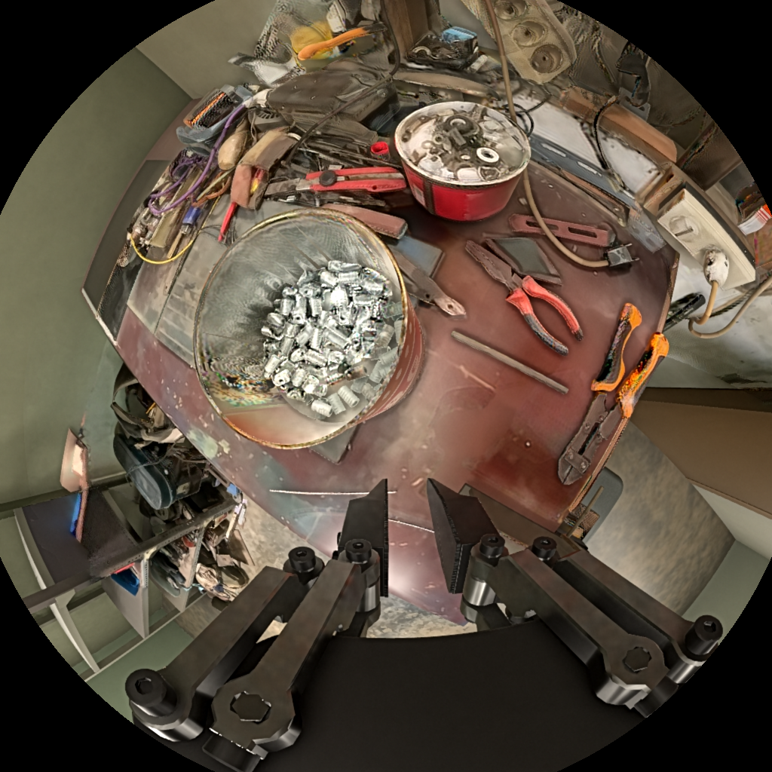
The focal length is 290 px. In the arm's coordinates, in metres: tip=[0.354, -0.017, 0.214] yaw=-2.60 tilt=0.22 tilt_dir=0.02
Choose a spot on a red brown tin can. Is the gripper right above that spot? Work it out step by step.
Red brown tin can: at (254, 291)
Spot straight below the gripper: (427, 427)
Gap right in the picture ~ -0.134 m
Gap up in the picture ~ 0.124 m
Picture right, in the arm's axes = (cos(yaw), sin(yaw)) = (cos(-2.60), sin(-2.60)) = (-0.857, -0.516)
Picture up, in the arm's axes = (-sin(yaw), cos(yaw)) = (0.516, -0.857)
Move = gap right * picture right + gap up * picture up = -0.134 * (-0.857, -0.516) + 0.124 * (0.516, -0.857) = (0.179, -0.037) m
Target = tip + move = (0.354, -0.017) + (0.179, -0.037) = (0.533, -0.054) m
Distance to move = sqrt(0.179**2 + (-0.037)**2) = 0.183 m
Lined up (within 0.02 m)? 0.183 >= 0.02, so no
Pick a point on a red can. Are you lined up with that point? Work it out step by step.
Red can: at (461, 208)
Spot straight below the gripper: (427, 427)
Gap right in the picture ~ 0.044 m
Gap up in the picture ~ 0.228 m
Picture right, in the arm's axes = (cos(yaw), sin(yaw)) = (cos(-2.60), sin(-2.60)) = (-0.857, -0.516)
Picture up, in the arm's axes = (-sin(yaw), cos(yaw)) = (0.516, -0.857)
Move = gap right * picture right + gap up * picture up = 0.044 * (-0.857, -0.516) + 0.228 * (0.516, -0.857) = (0.080, -0.218) m
Target = tip + move = (0.354, -0.017) + (0.080, -0.218) = (0.434, -0.235) m
Distance to move = sqrt(0.080**2 + (-0.218)**2) = 0.232 m
Lined up (within 0.02 m)? 0.232 >= 0.02, so no
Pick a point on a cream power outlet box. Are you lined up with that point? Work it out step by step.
Cream power outlet box: at (669, 218)
Spot straight below the gripper: (427, 427)
Gap right in the picture ~ 0.286 m
Gap up in the picture ~ 0.226 m
Picture right, in the arm's axes = (cos(yaw), sin(yaw)) = (cos(-2.60), sin(-2.60)) = (-0.857, -0.516)
Picture up, in the arm's axes = (-sin(yaw), cos(yaw)) = (0.516, -0.857)
Move = gap right * picture right + gap up * picture up = 0.286 * (-0.857, -0.516) + 0.226 * (0.516, -0.857) = (-0.128, -0.341) m
Target = tip + move = (0.354, -0.017) + (-0.128, -0.341) = (0.226, -0.358) m
Distance to move = sqrt((-0.128)**2 + (-0.341)**2) = 0.364 m
Lined up (within 0.02 m)? 0.364 >= 0.02, so no
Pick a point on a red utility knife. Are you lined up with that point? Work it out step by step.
Red utility knife: at (341, 182)
Spot straight below the gripper: (427, 427)
Gap right in the picture ~ -0.093 m
Gap up in the picture ~ 0.291 m
Picture right, in the arm's axes = (cos(yaw), sin(yaw)) = (cos(-2.60), sin(-2.60)) = (-0.857, -0.516)
Picture up, in the arm's axes = (-sin(yaw), cos(yaw)) = (0.516, -0.857)
Move = gap right * picture right + gap up * picture up = -0.093 * (-0.857, -0.516) + 0.291 * (0.516, -0.857) = (0.230, -0.201) m
Target = tip + move = (0.354, -0.017) + (0.230, -0.201) = (0.584, -0.218) m
Distance to move = sqrt(0.230**2 + (-0.201)**2) = 0.305 m
Lined up (within 0.02 m)? 0.305 >= 0.02, so no
